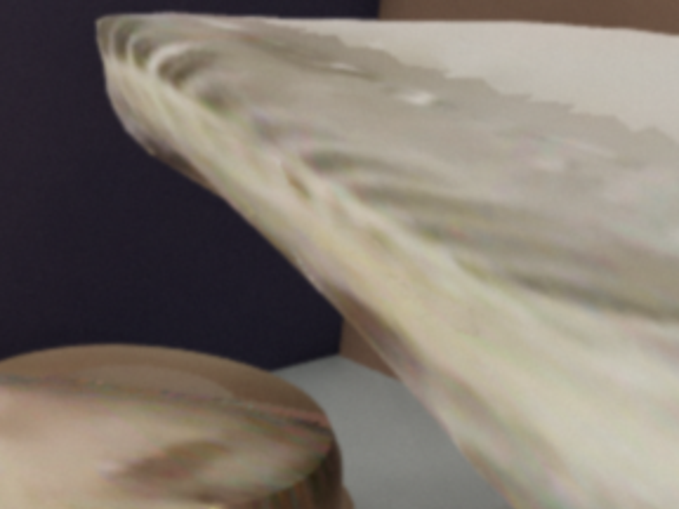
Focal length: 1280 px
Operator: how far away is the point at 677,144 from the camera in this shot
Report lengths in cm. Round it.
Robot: ~25cm
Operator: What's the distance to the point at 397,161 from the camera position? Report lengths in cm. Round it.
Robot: ~26cm
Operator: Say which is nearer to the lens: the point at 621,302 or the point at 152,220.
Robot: the point at 621,302
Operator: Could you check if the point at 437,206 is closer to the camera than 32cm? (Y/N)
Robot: Y
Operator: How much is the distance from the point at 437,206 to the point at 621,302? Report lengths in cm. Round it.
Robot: ~4cm
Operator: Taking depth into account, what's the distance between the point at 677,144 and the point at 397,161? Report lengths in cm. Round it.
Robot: ~5cm
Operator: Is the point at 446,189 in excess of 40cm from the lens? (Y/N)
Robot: N
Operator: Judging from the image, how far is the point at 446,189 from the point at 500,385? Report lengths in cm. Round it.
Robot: ~4cm
